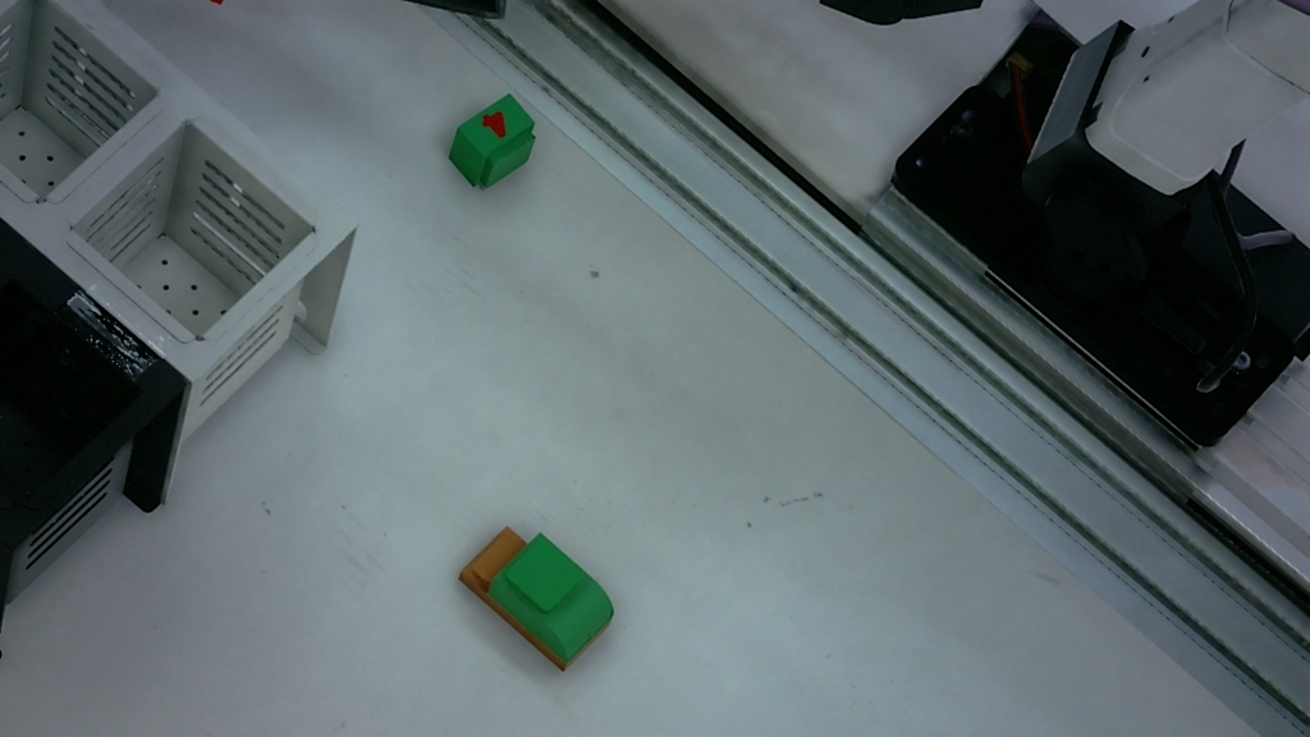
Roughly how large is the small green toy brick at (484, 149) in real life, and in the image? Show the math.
Real size ~ 4.5 cm
Endpoints: (456, 168), (532, 118)
Size in the image = sqrt((532 - 456)**2 + (168 - 118)**2) = 91 px
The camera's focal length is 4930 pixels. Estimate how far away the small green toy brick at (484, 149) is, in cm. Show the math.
Depth = focal length * real size / size in the image = 4930 * 4.5 / 91 = 243.8 cm
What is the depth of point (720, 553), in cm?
223.5
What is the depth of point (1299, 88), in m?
2.080
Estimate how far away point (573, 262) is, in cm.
228.5
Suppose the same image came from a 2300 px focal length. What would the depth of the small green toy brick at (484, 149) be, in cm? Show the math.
Depth = focal length * real size / size in the image = 2300 * 4.5 / 91 = 113.7 cm
